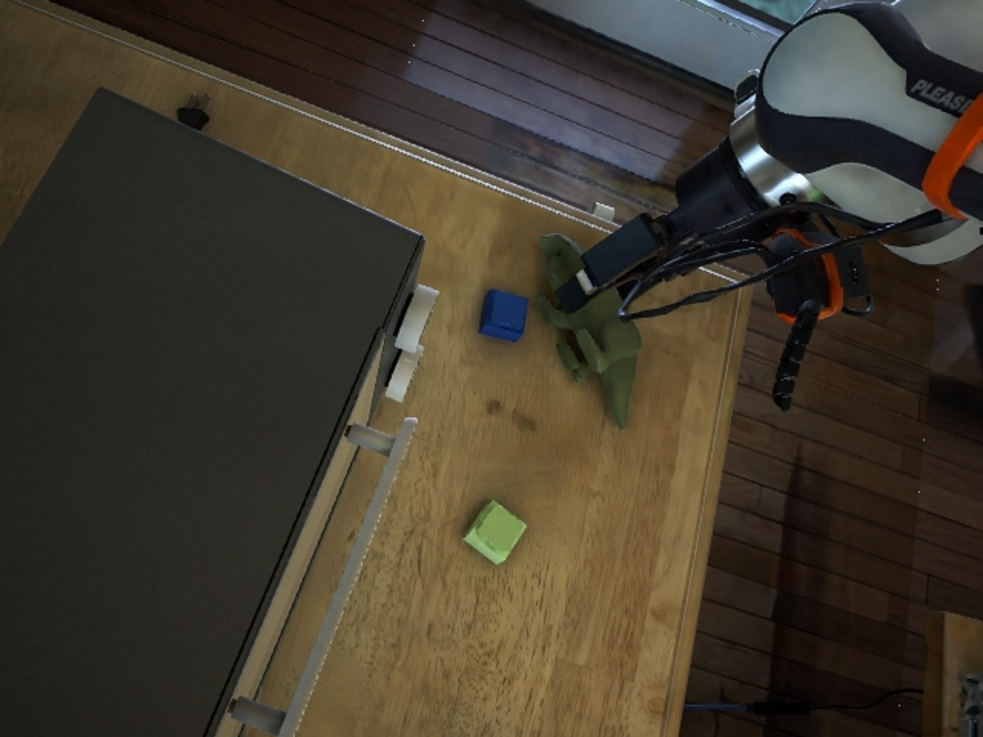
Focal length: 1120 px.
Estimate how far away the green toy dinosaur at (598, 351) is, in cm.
89.6
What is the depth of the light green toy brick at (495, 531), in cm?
84.6
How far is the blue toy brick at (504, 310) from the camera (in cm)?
89.6
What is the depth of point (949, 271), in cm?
226.8
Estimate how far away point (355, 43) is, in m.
2.022
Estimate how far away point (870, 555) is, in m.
1.987
